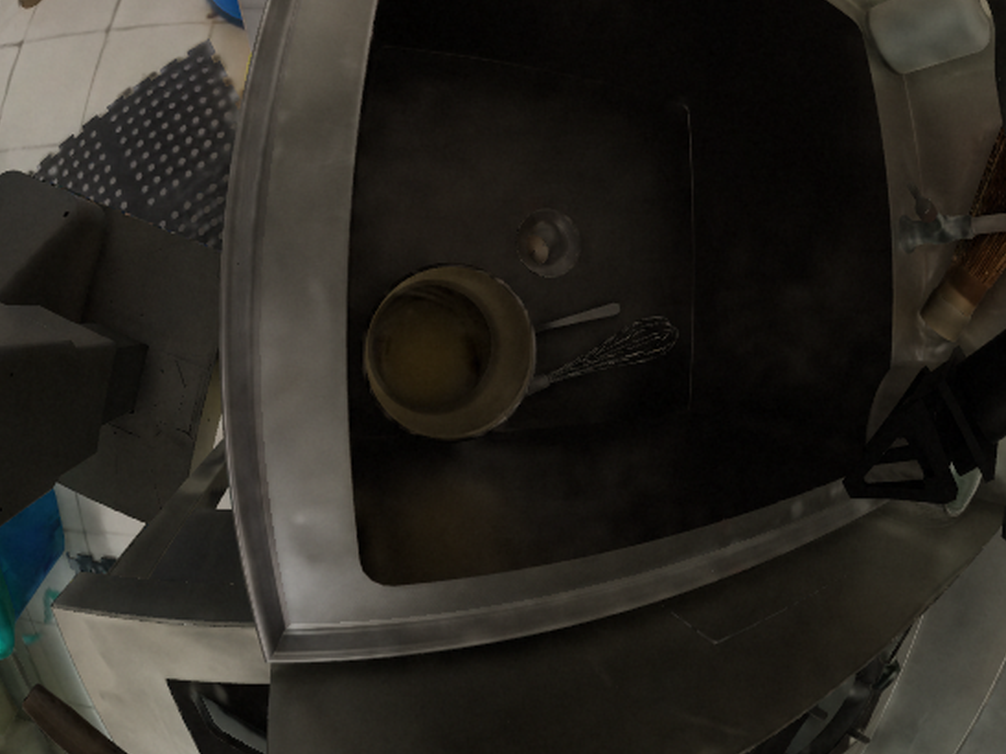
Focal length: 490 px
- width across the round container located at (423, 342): 19.6 cm
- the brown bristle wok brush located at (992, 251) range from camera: 35.4 cm
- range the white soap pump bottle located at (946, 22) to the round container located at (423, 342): 70.6 cm
